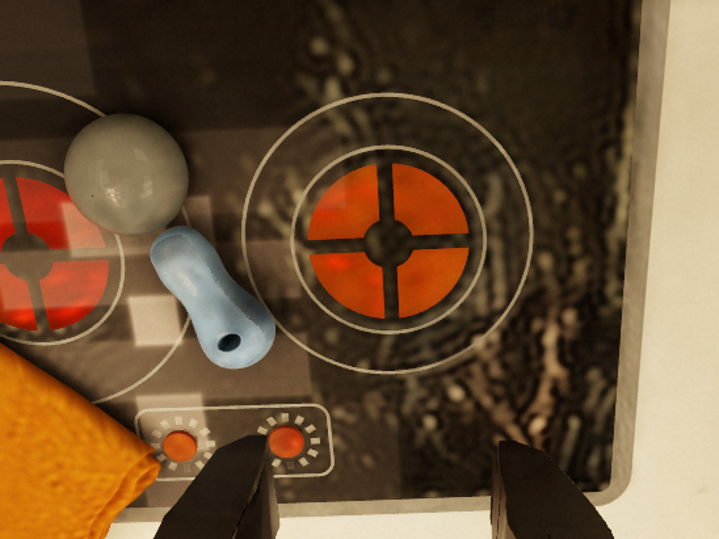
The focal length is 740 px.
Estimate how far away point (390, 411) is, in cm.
24.7
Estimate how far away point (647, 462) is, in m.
0.258
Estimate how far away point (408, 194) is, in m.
0.222
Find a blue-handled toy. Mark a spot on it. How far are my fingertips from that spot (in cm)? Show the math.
Where the fingertips would meet: at (380, 466), depth ≈ 17.1 cm
Blue-handled toy: at (117, 165), depth ≈ 20.3 cm
Forward = object depth − fingertip depth = 20.3 − 17.1 = 3.2 cm
Right of the fingertips ≈ -7.2 cm
Down from the fingertips ≈ -7.5 cm
Straight-line distance = √(forward² + right² + down²) = √(3.2² + (-7.2)² + (-7.5)²) = 10.9 cm
